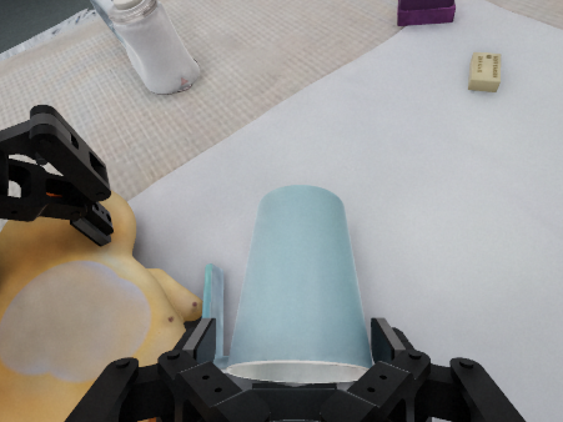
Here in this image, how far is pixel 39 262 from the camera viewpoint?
225 millimetres

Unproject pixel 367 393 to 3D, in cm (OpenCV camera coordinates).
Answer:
(2.8, 5.6, 11.6)

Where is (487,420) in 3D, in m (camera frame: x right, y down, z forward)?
(0.064, 0.062, 0.111)

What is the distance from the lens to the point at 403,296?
0.236 metres

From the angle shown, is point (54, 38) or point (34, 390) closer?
point (34, 390)

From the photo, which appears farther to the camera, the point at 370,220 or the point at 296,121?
the point at 296,121

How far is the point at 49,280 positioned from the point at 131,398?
0.110 meters

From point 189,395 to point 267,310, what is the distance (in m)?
0.061

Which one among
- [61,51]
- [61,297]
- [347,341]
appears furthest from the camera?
[61,51]

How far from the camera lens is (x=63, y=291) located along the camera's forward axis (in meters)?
0.203

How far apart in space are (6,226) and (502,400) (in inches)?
12.01

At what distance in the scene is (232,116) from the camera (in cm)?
35.0

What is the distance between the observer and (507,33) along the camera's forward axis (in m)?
0.322

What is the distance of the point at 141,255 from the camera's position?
29.4 cm

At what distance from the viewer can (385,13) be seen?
0.381m

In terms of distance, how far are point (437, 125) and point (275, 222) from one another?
191mm

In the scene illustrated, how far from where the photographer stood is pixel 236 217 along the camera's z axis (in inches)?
11.44
